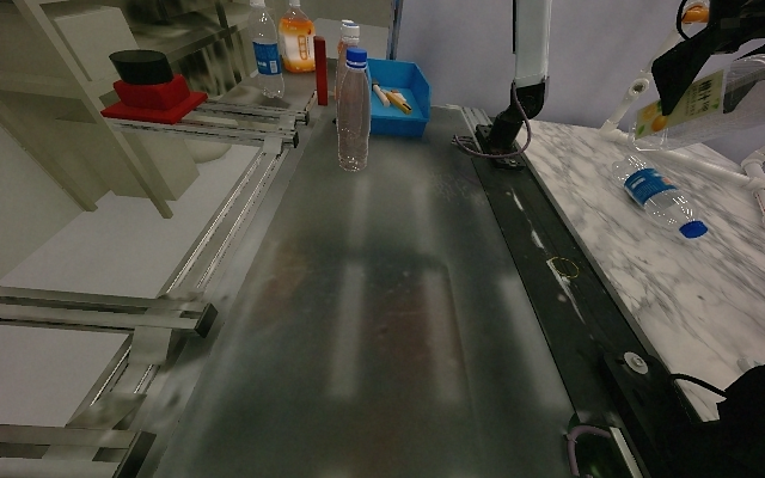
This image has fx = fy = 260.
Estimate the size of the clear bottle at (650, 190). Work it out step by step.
Actual span ≈ 20.4 cm
Endpoints: (616, 161), (690, 224)
Span in pixels = √((690 − 616)² + (224 − 161)²) = 97 px
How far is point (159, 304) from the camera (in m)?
0.274
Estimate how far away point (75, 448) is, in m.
0.196
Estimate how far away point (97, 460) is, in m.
0.197
